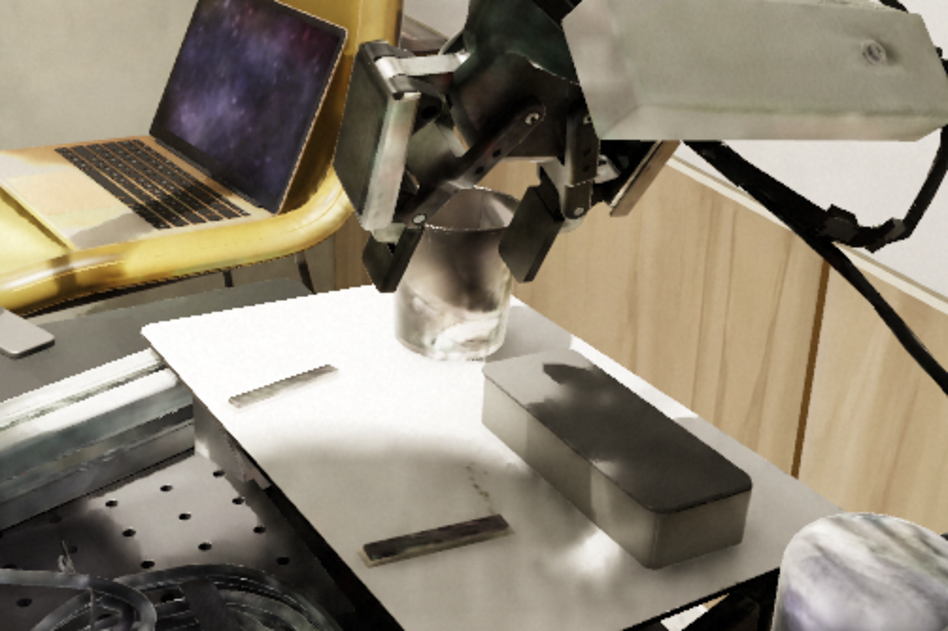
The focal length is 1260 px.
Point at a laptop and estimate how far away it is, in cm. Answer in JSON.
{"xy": [223, 85], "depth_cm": 141.0}
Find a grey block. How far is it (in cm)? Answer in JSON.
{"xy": [643, 450], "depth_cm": 49.7}
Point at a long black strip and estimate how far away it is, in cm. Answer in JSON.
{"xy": [204, 594], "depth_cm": 47.9}
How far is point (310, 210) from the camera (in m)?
1.229
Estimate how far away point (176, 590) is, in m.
0.519
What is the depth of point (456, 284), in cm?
60.1
